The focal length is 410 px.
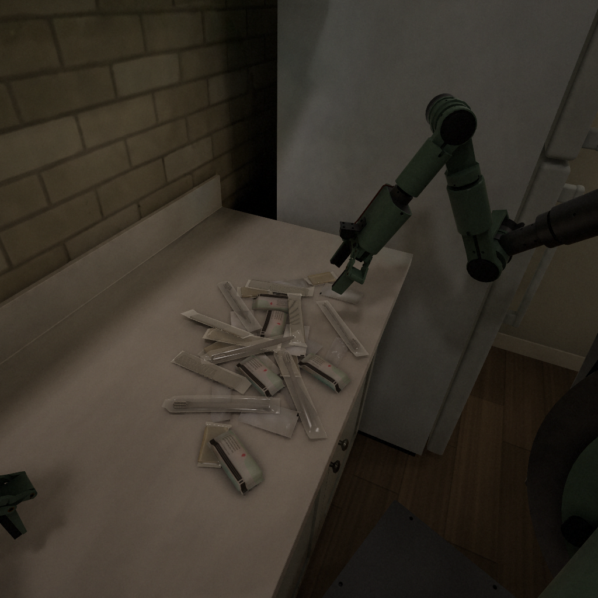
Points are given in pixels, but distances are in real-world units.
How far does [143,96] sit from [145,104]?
0.052ft

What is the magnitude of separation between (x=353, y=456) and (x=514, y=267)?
3.195 ft

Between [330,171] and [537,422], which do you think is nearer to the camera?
[330,171]

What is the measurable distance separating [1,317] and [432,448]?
1.42 m

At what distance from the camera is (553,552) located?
7.41 inches

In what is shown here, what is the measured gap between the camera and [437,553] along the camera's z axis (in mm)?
1025

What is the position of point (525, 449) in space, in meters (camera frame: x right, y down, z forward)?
(0.936, 0.623, 1.680)

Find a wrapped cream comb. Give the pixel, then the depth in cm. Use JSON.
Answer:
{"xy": [308, 292], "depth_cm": 92.5}

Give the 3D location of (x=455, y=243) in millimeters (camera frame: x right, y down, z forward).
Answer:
(411, -145, 1067)

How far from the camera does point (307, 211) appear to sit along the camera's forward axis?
47.51 inches

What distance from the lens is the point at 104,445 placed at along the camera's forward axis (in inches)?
24.23

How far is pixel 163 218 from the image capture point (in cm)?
102.9

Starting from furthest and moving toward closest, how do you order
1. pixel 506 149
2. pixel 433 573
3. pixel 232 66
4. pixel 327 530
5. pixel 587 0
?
pixel 327 530
pixel 232 66
pixel 433 573
pixel 506 149
pixel 587 0

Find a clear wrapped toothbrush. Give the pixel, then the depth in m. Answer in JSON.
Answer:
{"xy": [282, 340], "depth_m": 0.773}

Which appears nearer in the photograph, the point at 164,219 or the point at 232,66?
the point at 164,219

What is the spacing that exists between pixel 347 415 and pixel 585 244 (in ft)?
5.22

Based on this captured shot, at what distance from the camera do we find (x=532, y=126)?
2.810ft

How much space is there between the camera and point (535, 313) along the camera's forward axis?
1982mm

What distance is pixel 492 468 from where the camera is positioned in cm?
160.7
